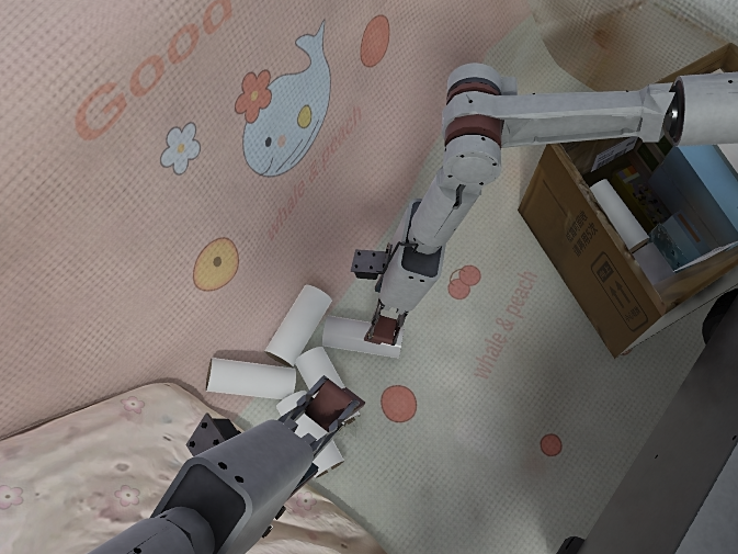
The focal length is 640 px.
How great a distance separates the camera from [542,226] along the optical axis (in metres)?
0.872

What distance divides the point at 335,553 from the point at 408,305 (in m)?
0.292

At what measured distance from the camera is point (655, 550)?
1.360 feet

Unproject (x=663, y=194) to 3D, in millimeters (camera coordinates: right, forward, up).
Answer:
(417, 868, 116)

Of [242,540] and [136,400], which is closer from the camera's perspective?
[242,540]

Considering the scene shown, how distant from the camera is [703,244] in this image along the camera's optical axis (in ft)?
2.686

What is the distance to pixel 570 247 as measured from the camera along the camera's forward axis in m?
0.817

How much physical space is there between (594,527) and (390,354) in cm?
34.3

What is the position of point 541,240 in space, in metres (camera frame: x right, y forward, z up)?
(0.249, 0.898, 0.051)

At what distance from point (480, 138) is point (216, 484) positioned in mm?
312

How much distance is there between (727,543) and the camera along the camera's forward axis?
1.278 feet

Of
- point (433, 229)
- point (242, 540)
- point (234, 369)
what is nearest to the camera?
point (242, 540)

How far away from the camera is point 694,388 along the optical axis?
1.878 feet

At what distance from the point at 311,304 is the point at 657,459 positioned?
1.501 feet

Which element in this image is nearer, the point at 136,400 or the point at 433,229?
the point at 433,229

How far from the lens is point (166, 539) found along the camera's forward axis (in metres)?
0.299

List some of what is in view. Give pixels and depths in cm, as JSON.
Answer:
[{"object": "white paper tube", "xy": [301, 330], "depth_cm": 82.0}, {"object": "light blue box", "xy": [715, 199], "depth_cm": 76.6}]

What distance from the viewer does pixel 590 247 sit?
2.506 feet
